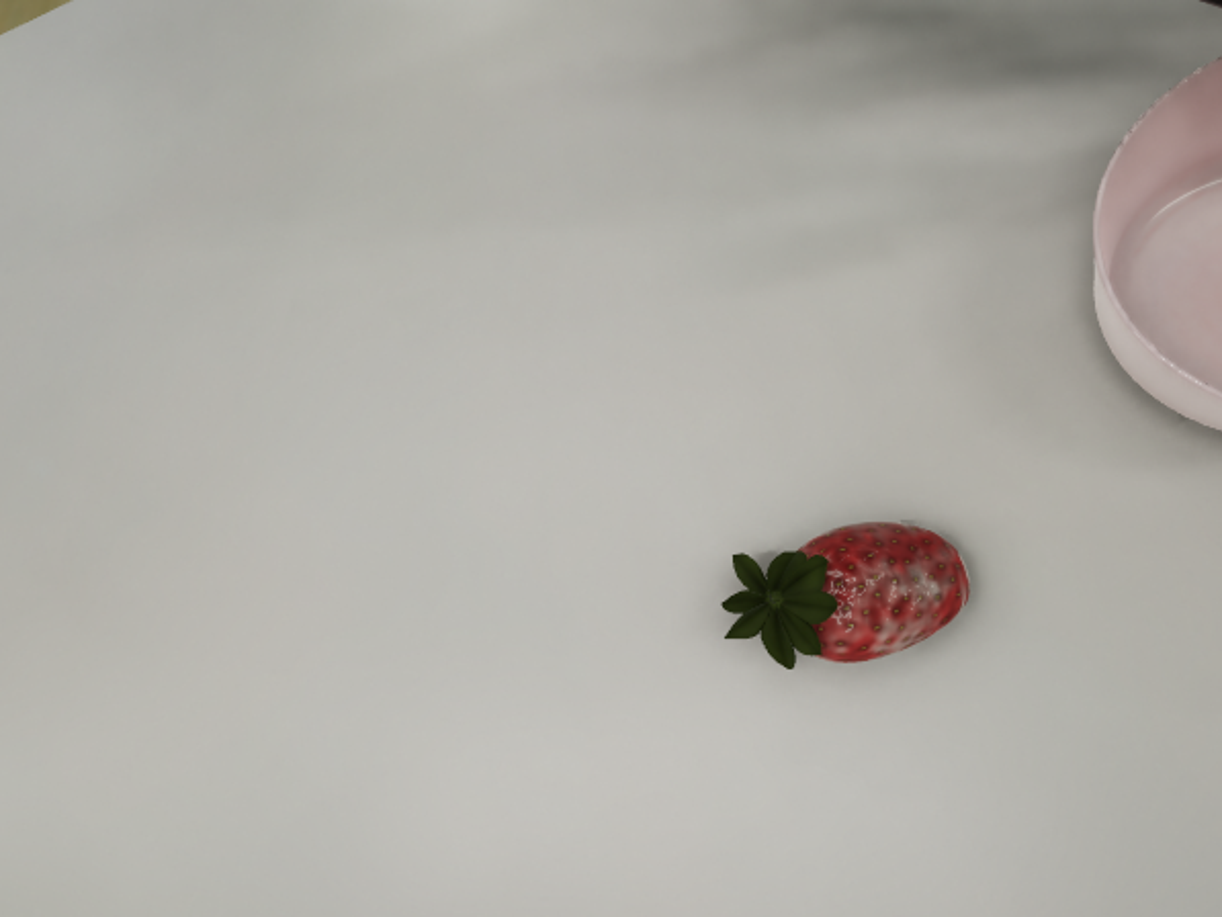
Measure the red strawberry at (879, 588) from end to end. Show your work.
Real size ~ 7.3 cm
Endpoints: (739, 616), (965, 571)
Size in the image = sqrt((965 - 739)**2 + (616 - 571)**2) = 230 px
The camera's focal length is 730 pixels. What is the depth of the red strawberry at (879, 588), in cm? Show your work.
Depth = focal length * real size / size in the image = 730 * 7.3 / 230 = 23.2 cm
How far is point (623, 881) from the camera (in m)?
0.25
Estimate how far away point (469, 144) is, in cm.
35.7
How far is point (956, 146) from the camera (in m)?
0.28
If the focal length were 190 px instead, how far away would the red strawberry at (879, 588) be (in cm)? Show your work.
Depth = focal length * real size / size in the image = 190 * 7.3 / 230 = 6.0 cm
